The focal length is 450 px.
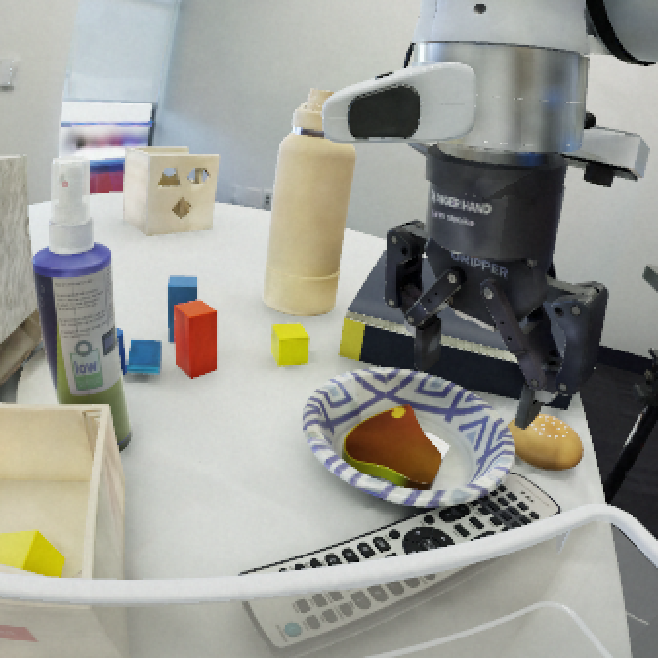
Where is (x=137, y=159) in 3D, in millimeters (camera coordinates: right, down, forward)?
(-352, -292, 727)

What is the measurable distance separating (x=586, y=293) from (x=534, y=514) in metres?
0.146

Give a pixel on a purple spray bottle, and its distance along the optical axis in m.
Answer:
(77, 323), 0.235 m

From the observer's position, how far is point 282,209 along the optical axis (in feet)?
1.607

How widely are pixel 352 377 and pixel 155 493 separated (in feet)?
0.562

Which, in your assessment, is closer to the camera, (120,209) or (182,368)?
(182,368)

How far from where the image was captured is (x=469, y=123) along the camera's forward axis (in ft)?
0.544

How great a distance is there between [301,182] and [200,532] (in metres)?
0.356

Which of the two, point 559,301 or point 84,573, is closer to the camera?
point 84,573

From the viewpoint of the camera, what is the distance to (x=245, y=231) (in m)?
0.851

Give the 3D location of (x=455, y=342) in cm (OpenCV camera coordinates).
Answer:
(12.1, 1.4, 42.2)

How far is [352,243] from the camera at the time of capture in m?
0.876

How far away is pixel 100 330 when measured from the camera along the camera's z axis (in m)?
0.249

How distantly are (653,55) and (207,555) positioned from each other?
364 millimetres

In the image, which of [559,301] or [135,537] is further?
[135,537]

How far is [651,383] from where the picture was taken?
31.0 centimetres

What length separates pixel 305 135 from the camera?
0.457 meters

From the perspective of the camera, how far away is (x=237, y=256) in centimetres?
70.7
